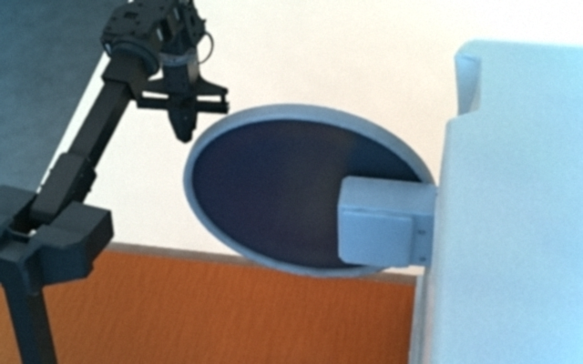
Guess how far the washing machine door located at (296,196) is from the lens.
Answer: 870 millimeters
Work out how far the surface at (446,15) is from the washing machine door located at (296,196).
Answer: 677 millimeters
I need to know which is nearer the camera, the surface at (261,169) or the surface at (194,242).
Answer: The surface at (261,169)
Who's farther from the camera here, the surface at (419,22) or the surface at (535,171)?
Answer: The surface at (419,22)
Now find how far the surface at (38,185) is from the surface at (419,22).
Answer: 1238 millimeters
How far is the surface at (194,242) away from the surface at (261,169)?
Answer: 310 millimeters
Looking from the camera, how much further away is the surface at (38,185) than the surface at (446,15)?
Answer: 773 millimeters
What's the distance to the surface at (412,106) from the camera position?
Answer: 1269 millimeters
